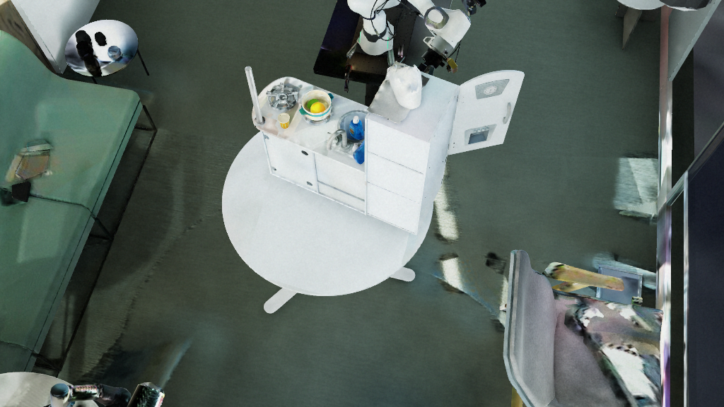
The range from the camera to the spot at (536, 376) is 10ft.
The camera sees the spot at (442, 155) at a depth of 10ft.
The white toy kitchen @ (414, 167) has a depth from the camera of 9ft.
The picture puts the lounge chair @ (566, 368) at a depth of 11ft.
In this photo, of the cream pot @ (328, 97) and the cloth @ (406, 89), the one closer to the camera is the cloth.
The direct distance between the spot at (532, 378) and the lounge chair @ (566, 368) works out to 1ft.
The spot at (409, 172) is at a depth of 9ft.
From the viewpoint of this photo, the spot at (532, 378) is 10ft away.
